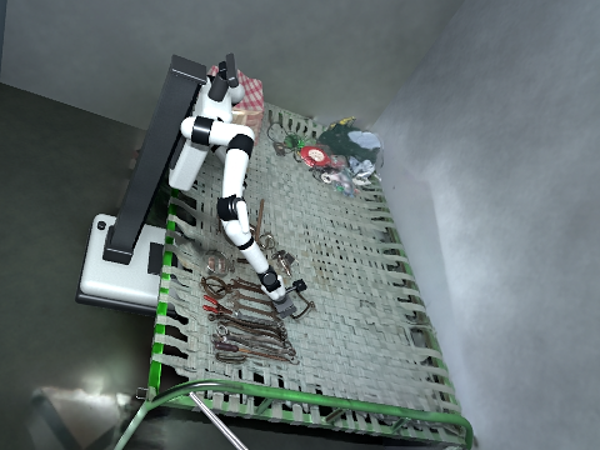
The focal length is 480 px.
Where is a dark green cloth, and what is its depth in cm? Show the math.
Location: (338, 138)
Opposite edges: (333, 122), (374, 163)
Span in pixels = √((374 - 333)² + (163 - 122)²) = 58 px
Actual span ≈ 38.4 cm
Depth = focal length × actual span / span in pixels = 480 × 38.4 / 58 = 317.8 cm
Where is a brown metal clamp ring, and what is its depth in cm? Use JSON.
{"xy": [205, 286], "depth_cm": 196.7}
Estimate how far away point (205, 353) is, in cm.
176.3
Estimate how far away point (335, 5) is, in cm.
281.2
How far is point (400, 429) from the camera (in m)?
1.85
